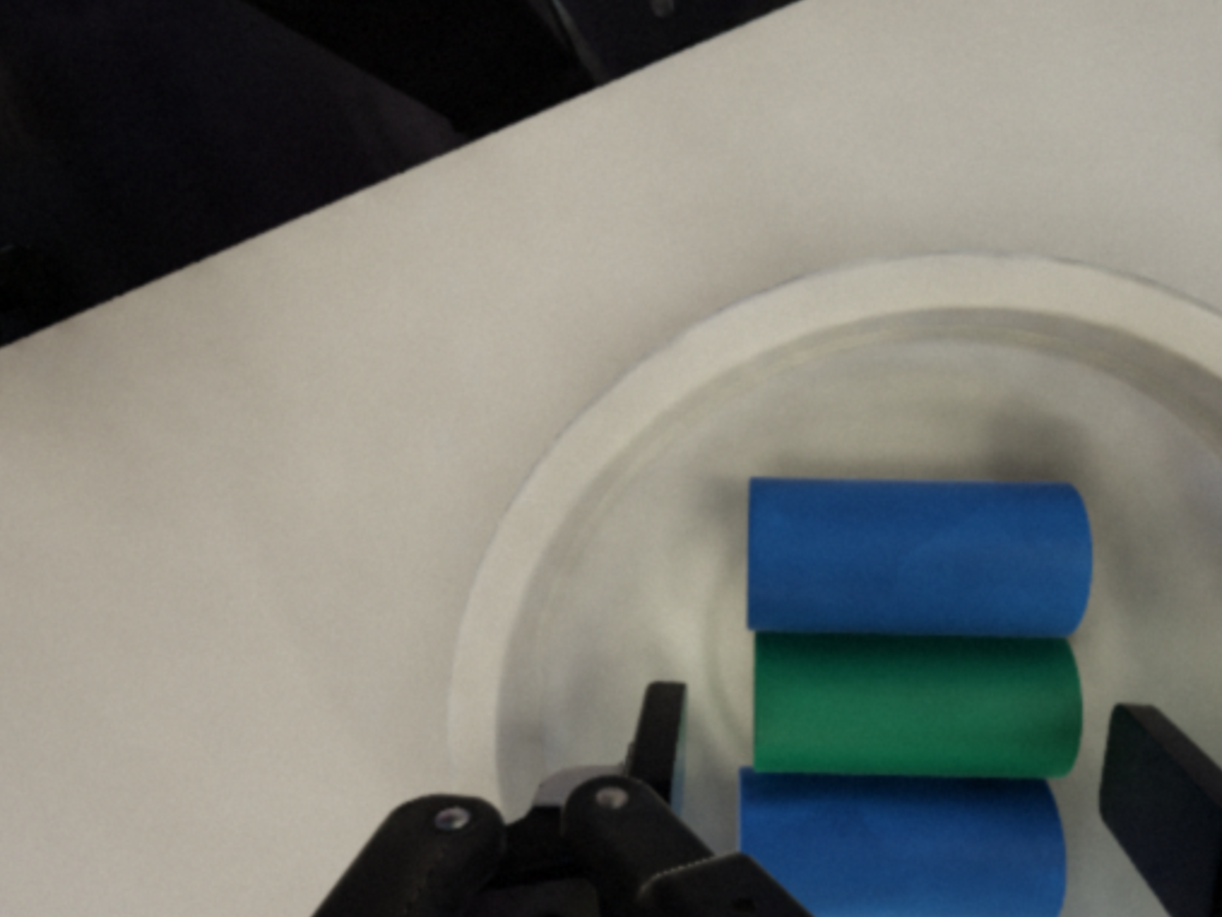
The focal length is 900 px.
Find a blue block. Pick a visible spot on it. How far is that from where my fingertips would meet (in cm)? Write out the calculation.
Where the fingertips would meet: at (888, 716), depth ≈ 16.5 cm
Blue block: at (927, 557), depth ≈ 15.8 cm
Ahead = object depth - fingertip depth = 15.8 - 16.5 = -0.7 cm
Right of the fingertips ≈ 0.5 cm
Down from the fingertips ≈ -2.9 cm
Total distance = sqrt(ahead^2 + right^2 + down^2) = sqrt((-0.7)^2 + 0.5^2 + (-2.9)^2) = 3.0 cm
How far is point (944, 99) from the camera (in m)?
0.173
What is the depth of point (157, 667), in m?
0.209
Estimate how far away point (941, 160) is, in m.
0.176
